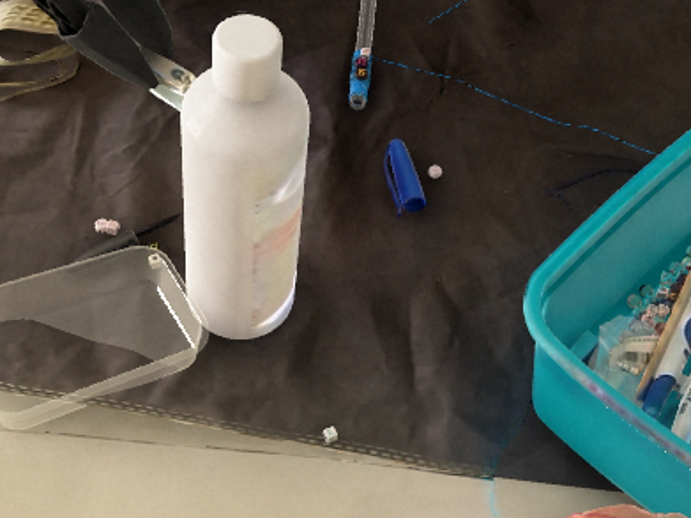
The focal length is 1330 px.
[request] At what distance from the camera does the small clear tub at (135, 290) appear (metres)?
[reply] 0.605
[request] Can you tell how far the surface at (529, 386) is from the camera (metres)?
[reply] 0.593
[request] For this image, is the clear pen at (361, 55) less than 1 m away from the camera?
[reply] Yes
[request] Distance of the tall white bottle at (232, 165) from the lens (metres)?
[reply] 0.495
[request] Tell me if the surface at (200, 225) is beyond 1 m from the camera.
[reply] No
